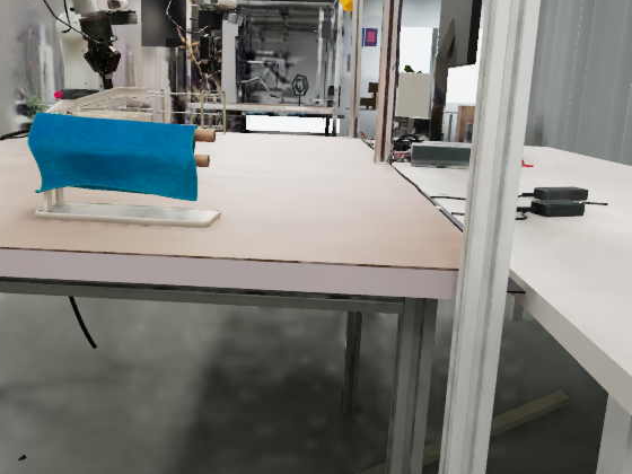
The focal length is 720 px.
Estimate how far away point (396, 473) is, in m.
0.91
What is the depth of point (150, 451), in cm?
182.8
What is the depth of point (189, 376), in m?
2.32
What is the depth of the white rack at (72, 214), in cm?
97.6
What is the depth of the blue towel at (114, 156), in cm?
95.7
